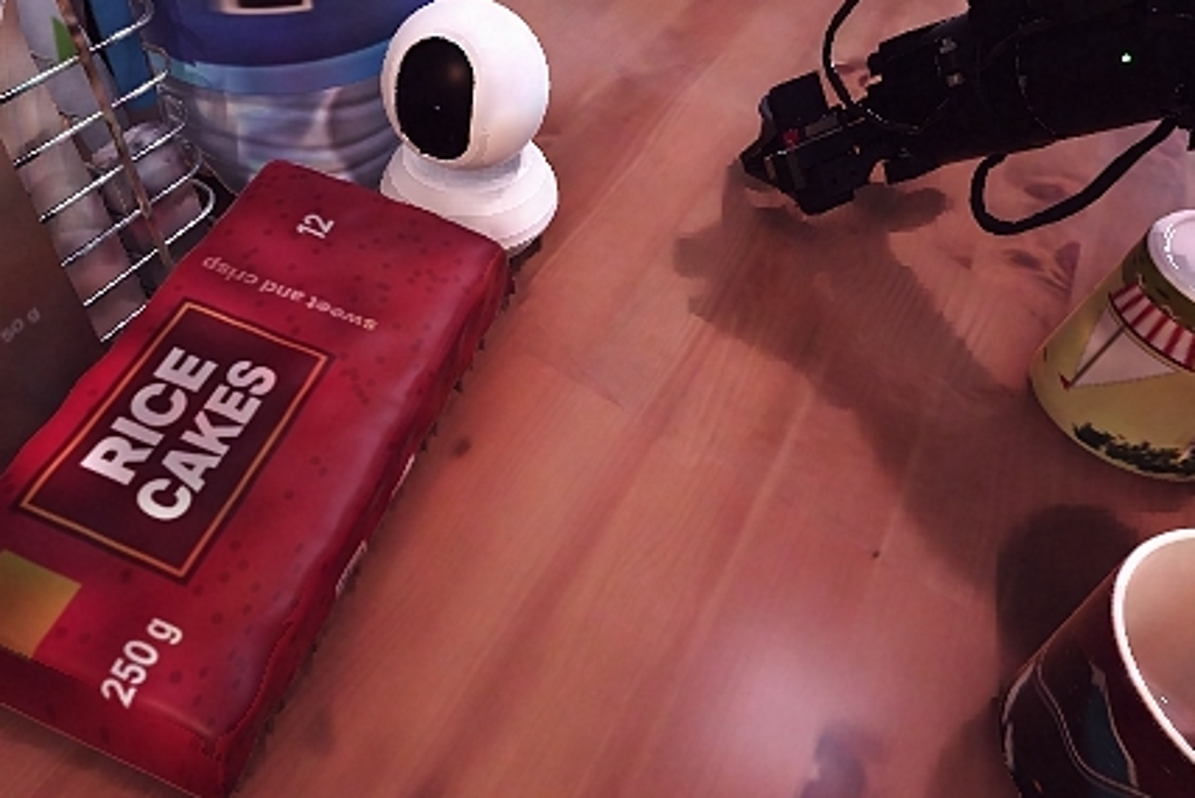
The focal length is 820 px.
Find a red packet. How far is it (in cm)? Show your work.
Pixel: (309, 351)
Edges: (44, 724), (350, 182)
Apparent size = sqrt((350 - 44)^2 + (724 - 182)^2) = 622 px
True size: about 22.5 cm
Distance = focal length * true size / apparent size = 820 * 22.5 / 622 = 29.7 cm
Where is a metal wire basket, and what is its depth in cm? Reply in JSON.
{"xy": [127, 166], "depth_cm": 31.9}
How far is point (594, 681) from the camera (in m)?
0.274
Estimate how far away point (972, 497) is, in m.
0.326
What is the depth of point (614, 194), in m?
0.446
